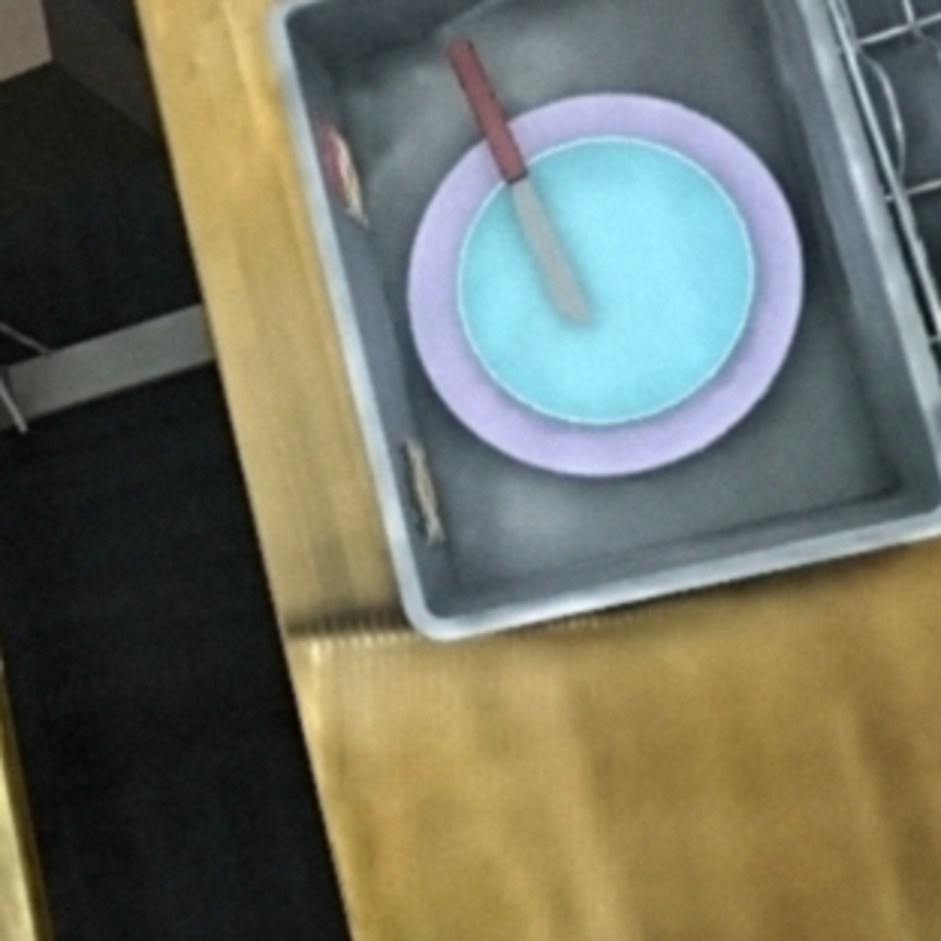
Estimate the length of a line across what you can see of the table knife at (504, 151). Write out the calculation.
Real span ≈ 19.6 cm
Edge pixels: (457, 42), (580, 325)
Apparent span = √((580 - 457)² + (325 - 42)²) = 309 px
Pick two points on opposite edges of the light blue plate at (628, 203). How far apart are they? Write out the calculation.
Real span ≈ 18.1 cm
Edge pixels: (459, 280), (754, 280)
Apparent span = 754 - 459 = 295 px
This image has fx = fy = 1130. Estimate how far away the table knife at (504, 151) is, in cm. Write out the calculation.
Depth = focal length · real span / apparent span = 1130 · 19.6 / 309 = 71.7 cm
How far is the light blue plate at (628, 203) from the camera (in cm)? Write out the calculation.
Depth = focal length · real span / apparent span = 1130 · 18.1 / 295 = 69.3 cm
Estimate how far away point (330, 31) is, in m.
0.723
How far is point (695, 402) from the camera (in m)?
0.706
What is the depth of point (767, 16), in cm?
68.1
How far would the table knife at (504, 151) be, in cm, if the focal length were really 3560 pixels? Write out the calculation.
Depth = focal length · real span / apparent span = 3560 · 19.6 / 309 = 225.8 cm
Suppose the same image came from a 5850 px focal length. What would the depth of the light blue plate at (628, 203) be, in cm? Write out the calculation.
Depth = focal length · real span / apparent span = 5850 · 18.1 / 295 = 358.9 cm
